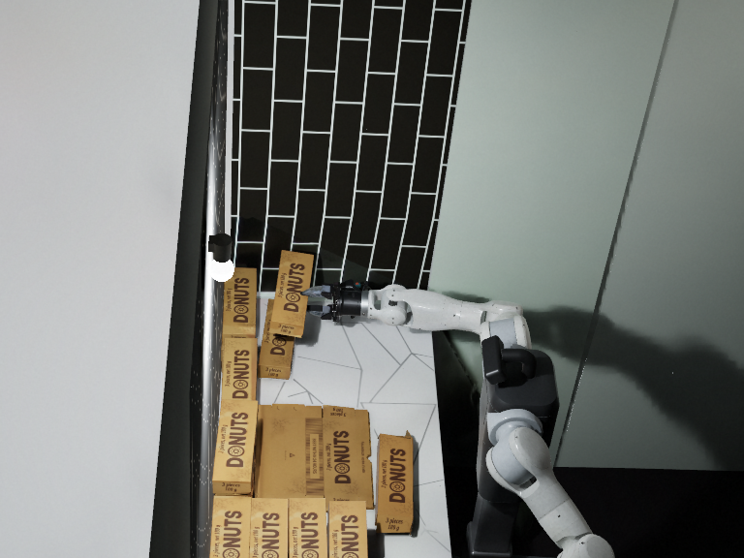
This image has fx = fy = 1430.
1. How wide does the hand have to open to take the brown donut box seen at x=398, y=480? A rough figure will do.
It measures about 0.1 m.
2. Compute the depth of the brown donut box seen at x=398, y=480 in camera coordinates. A rough figure will do.
About 3.8 m from the camera.
